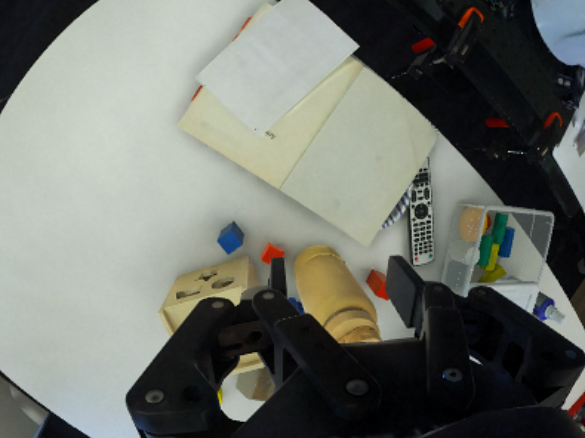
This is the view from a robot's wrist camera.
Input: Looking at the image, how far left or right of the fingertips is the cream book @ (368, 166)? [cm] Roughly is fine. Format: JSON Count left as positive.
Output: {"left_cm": -12}
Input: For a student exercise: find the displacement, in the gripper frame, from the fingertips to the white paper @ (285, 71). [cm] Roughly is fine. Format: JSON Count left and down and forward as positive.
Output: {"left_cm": 2, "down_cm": -15, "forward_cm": 36}
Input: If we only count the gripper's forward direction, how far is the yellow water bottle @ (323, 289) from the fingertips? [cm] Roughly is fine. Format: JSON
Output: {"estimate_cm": 23}
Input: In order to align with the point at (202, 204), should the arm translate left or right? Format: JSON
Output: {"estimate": "left"}
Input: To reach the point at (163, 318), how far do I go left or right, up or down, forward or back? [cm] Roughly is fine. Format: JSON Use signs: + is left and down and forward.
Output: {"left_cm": 19, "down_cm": 19, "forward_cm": 23}
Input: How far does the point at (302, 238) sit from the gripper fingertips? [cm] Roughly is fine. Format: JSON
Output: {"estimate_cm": 41}
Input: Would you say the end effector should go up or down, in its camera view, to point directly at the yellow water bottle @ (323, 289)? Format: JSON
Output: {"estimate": "down"}
